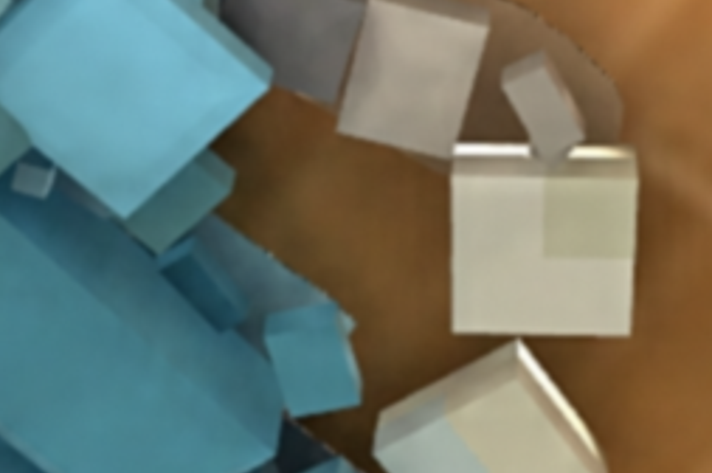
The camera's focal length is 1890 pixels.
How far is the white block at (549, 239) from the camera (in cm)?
15.5
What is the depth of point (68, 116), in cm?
14.1
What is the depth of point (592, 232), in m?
0.155
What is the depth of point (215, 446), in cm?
15.9
